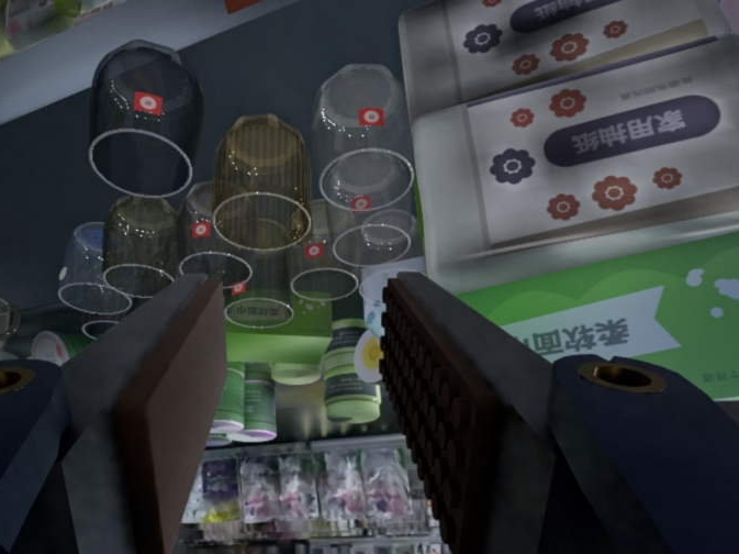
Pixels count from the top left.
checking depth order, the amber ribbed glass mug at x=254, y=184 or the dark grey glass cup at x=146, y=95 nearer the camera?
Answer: The dark grey glass cup.
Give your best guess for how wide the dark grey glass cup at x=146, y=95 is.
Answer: Roughly 82 millimeters.
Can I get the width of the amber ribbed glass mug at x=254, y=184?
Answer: Roughly 86 millimeters.
